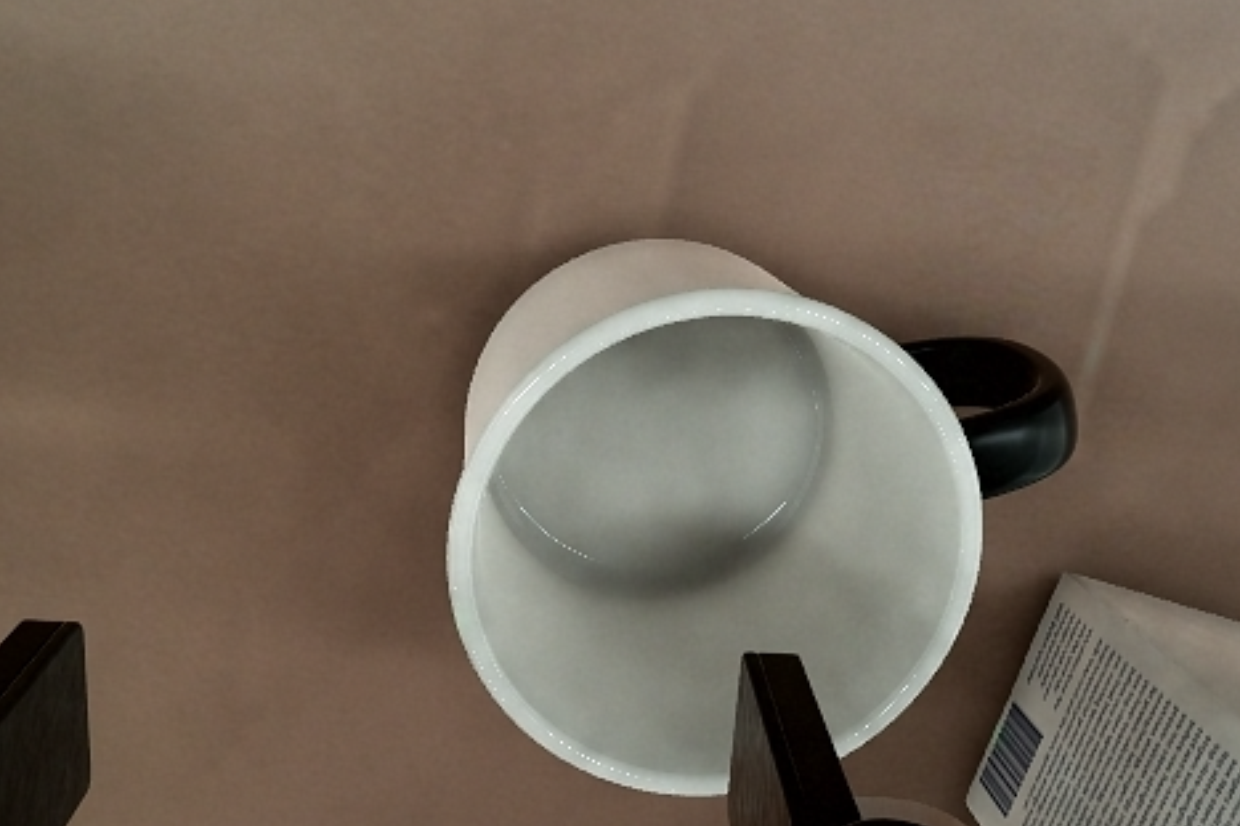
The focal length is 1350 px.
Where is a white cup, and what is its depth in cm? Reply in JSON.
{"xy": [779, 511], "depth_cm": 32.3}
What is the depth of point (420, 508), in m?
0.321
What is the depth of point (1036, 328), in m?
0.324
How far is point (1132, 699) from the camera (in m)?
0.302
